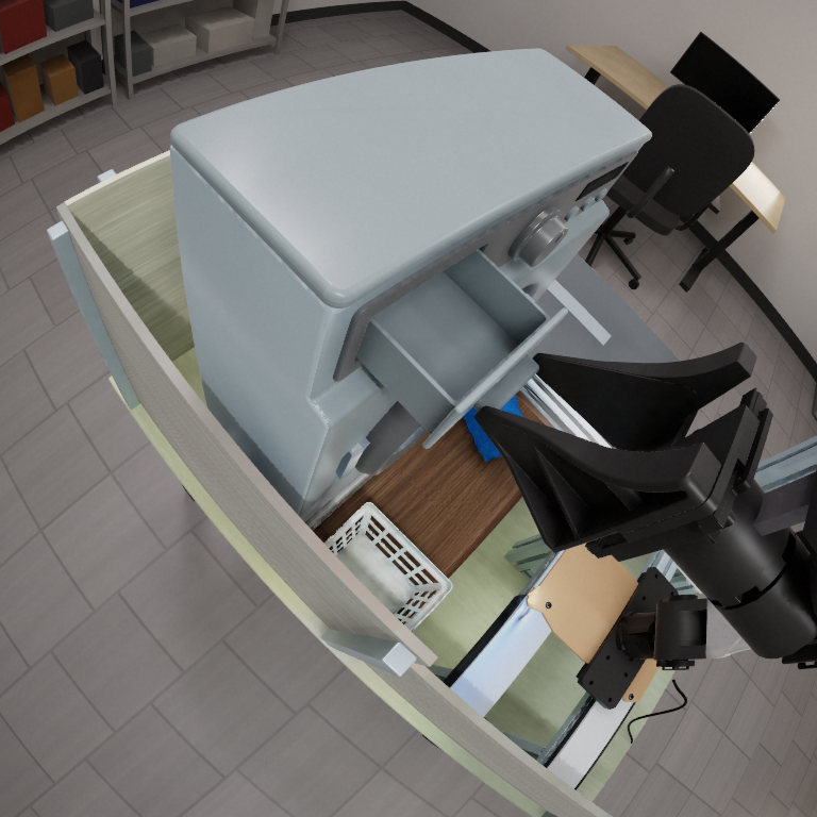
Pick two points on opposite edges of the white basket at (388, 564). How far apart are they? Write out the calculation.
Physical span ≈ 15.1 cm
Opposite edges: (345, 521), (433, 609)
Span in pixels = √((433 − 345)² + (609 − 521)²) = 124 px
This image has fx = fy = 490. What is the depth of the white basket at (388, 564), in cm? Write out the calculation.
Distance from the camera = focal length × physical span / span in pixels = 490 × 15.1 / 124 = 59.7 cm
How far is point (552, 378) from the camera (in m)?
0.268
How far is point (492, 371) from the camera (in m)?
0.240
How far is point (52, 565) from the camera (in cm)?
112.0
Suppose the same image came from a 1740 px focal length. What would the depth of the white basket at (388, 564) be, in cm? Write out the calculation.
Distance from the camera = focal length × physical span / span in pixels = 1740 × 15.1 / 124 = 211.9 cm
